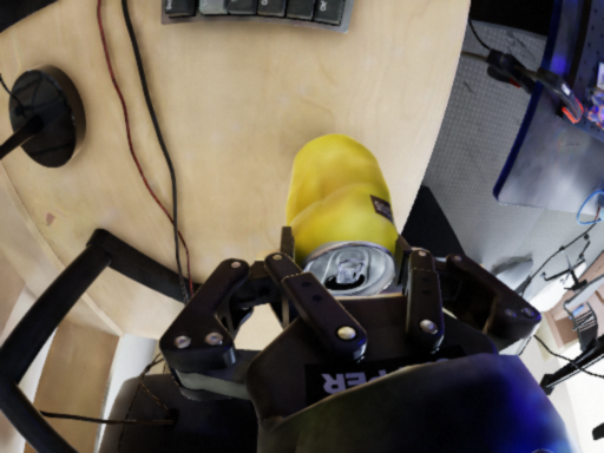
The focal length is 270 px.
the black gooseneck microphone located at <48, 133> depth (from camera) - 18.0 cm
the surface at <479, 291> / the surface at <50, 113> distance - 36.6 cm
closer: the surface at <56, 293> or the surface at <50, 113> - The surface at <50, 113>
